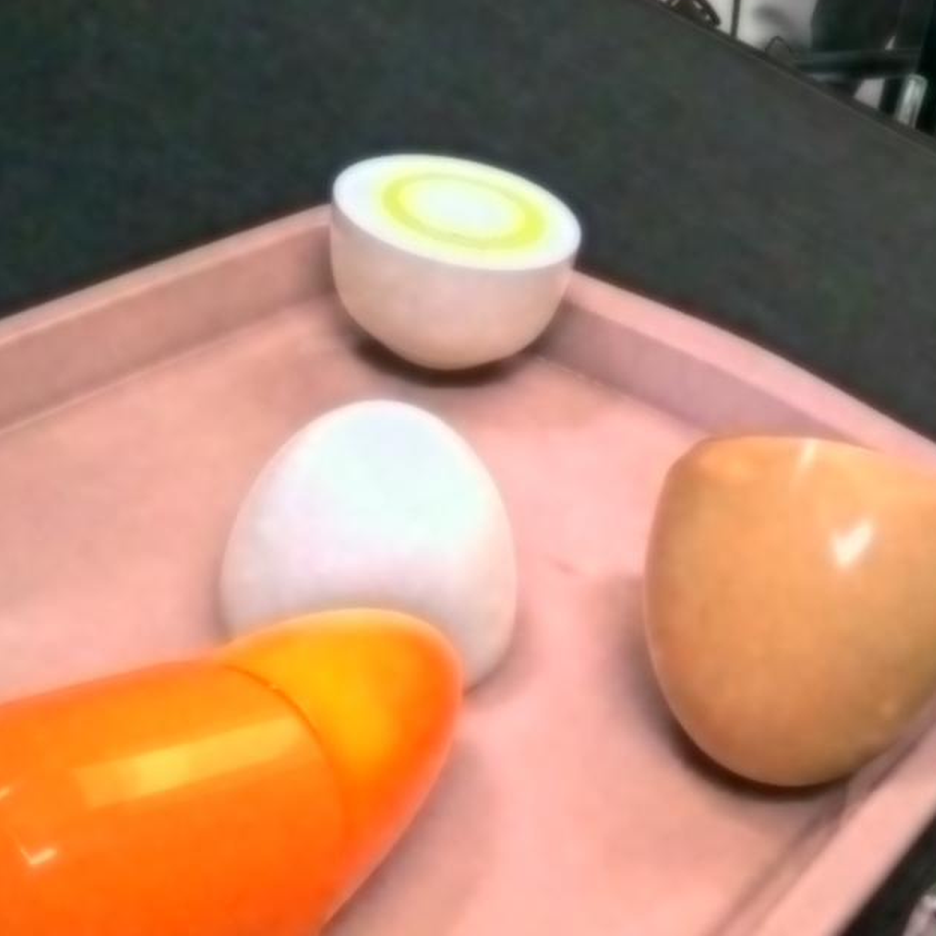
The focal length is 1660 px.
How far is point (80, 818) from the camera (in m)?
0.141
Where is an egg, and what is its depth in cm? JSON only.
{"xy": [431, 257], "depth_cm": 24.6}
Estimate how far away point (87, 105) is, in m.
0.339
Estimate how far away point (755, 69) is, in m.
0.422
